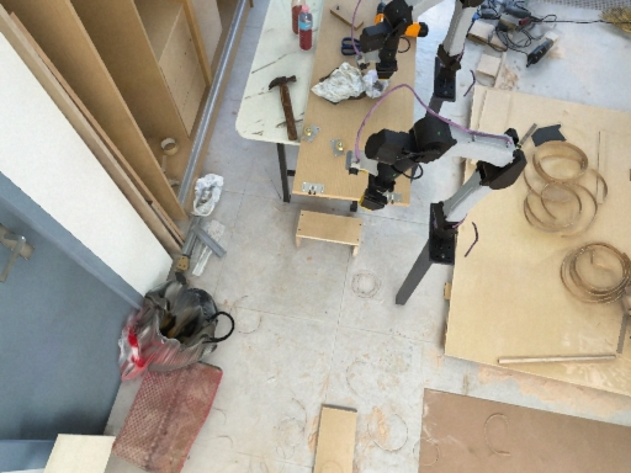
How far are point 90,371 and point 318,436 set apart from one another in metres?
0.933

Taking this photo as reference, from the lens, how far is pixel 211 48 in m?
2.560

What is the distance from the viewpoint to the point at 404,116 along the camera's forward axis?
1.637 metres

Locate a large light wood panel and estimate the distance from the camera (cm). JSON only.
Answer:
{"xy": [519, 271], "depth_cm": 214.6}

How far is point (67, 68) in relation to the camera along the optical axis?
1389mm

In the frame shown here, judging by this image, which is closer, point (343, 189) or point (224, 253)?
point (343, 189)

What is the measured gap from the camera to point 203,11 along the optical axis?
236.7 centimetres

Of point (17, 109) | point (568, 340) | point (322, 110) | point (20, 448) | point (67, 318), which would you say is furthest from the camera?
point (568, 340)

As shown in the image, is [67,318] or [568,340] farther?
[568,340]

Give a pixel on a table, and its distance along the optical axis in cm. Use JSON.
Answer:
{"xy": [264, 116], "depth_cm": 165.3}

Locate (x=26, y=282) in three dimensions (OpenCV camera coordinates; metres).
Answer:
(-0.806, 0.129, 1.255)

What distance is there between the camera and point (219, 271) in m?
2.188

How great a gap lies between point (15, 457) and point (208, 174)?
1.463 m

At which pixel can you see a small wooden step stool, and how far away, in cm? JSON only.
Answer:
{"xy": [349, 235], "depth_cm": 212.8}

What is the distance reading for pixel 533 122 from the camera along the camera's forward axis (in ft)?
8.262

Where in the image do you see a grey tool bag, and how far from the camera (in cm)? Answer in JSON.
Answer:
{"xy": [191, 320], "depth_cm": 199.2}

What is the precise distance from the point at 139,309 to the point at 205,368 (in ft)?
1.280

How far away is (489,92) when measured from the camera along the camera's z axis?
8.472 ft

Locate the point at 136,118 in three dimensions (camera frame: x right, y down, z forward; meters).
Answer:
(-0.895, -0.587, 2.247)

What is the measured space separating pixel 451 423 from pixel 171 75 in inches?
77.37

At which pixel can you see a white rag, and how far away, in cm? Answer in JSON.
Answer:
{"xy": [351, 83], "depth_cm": 167.5}

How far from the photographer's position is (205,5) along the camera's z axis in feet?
7.784
